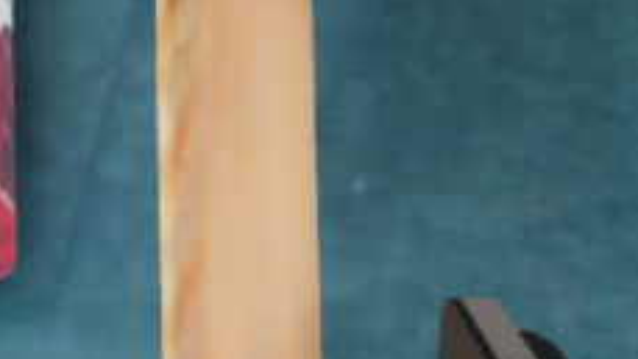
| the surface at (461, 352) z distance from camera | 144 mm. |
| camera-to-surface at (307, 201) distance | 162 mm. |
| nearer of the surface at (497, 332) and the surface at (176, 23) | The surface at (497, 332). |
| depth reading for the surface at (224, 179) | 155 mm. |
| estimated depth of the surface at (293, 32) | 163 mm. |
